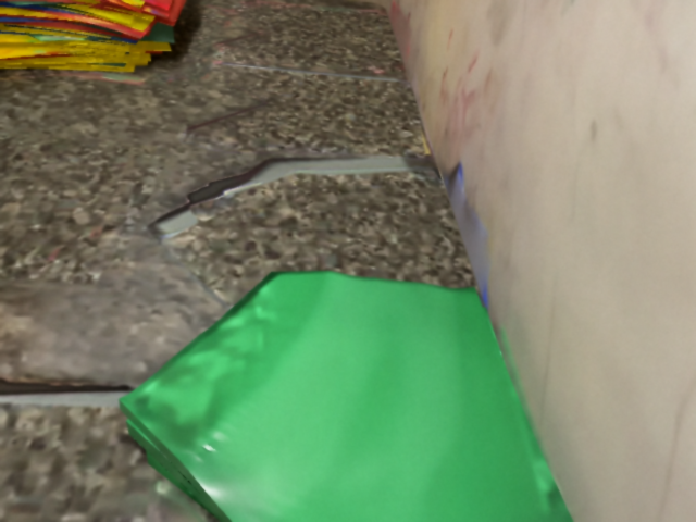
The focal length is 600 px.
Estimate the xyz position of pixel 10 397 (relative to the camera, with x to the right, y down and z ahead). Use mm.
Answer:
(-174, 70, 308)

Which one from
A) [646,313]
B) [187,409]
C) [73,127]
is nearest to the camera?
[646,313]

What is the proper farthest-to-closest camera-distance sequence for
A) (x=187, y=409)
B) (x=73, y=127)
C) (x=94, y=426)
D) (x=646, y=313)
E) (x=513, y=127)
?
(x=73, y=127), (x=513, y=127), (x=94, y=426), (x=187, y=409), (x=646, y=313)

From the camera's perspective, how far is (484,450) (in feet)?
0.92

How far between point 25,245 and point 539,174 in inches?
12.69

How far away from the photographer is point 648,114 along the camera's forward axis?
0.23 m

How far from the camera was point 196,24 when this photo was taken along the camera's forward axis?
66.5cm

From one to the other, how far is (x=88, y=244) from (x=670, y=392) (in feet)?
1.13

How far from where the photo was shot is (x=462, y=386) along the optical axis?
0.31 metres

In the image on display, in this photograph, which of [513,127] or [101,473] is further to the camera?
[513,127]

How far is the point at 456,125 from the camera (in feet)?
1.54

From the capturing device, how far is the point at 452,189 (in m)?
0.47

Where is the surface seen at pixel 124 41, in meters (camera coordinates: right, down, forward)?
(-0.203, -0.199, 0.541)

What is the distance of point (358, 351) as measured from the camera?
31.1 centimetres

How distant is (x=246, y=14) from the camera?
70.0 cm

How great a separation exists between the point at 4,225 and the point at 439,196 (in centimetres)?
31.5

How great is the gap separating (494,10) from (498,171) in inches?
4.32

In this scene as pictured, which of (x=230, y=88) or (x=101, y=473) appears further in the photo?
(x=230, y=88)

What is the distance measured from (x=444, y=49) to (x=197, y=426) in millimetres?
382

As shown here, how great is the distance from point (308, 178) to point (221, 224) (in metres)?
0.09

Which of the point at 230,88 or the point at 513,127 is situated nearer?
the point at 513,127

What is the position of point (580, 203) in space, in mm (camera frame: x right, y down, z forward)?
(108, -27, 278)

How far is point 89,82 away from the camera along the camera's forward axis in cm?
54.8
